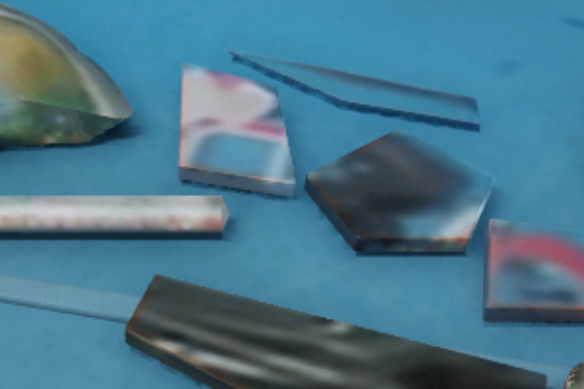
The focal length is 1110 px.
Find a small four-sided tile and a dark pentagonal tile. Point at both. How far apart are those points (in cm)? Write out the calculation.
Small four-sided tile: pixel (229, 132), depth ≈ 16.8 cm
Dark pentagonal tile: pixel (443, 194), depth ≈ 15.7 cm
Difference across the image ≈ 3.1 cm
Depth difference = 16.8 - 15.7 = 1.1 cm
Total distance = √(difference across the image² + depth difference²) = √(3.1² + 1.1²) = 3.3 cm
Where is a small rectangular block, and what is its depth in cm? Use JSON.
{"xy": [565, 279], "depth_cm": 14.6}
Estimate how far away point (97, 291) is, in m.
0.151
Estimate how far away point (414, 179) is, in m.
0.160
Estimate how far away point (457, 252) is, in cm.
15.5
